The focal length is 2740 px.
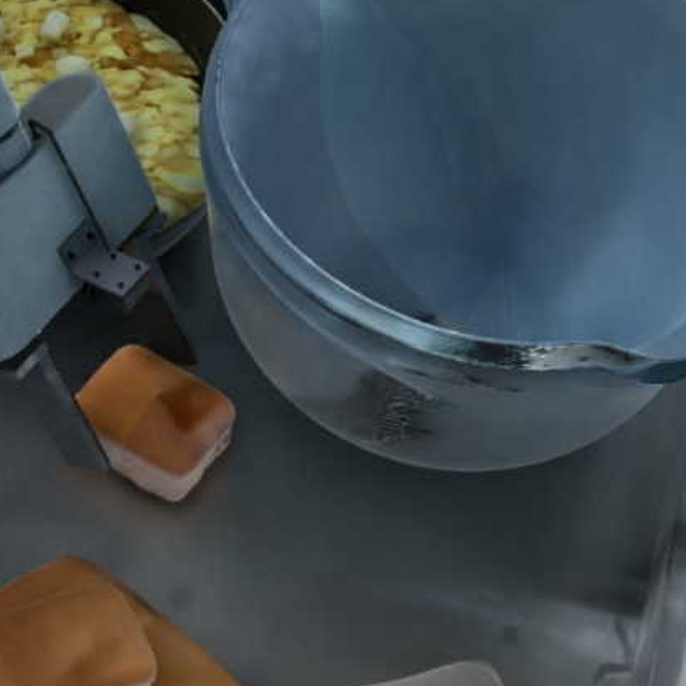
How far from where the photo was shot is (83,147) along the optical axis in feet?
4.972

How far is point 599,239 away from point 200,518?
312 millimetres

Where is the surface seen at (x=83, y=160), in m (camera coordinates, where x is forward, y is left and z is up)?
(1.517, 0.144, 0.101)

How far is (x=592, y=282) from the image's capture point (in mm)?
1696

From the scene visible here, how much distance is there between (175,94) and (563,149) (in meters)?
0.246

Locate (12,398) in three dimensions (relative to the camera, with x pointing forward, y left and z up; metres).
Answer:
(1.628, 0.197, -0.033)

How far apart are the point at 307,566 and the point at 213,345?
0.535 ft

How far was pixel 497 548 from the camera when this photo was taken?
1620 millimetres

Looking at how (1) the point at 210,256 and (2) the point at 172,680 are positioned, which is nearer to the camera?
(2) the point at 172,680

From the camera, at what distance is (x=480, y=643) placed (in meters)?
1.580

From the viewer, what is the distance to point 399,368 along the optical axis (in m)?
1.474

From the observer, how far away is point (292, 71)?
64.68 inches

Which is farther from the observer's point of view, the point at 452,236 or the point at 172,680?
the point at 452,236

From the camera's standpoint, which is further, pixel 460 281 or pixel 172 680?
pixel 460 281

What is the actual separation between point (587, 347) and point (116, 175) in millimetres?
288

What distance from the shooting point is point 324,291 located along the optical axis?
1.452 m

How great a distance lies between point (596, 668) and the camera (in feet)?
5.193
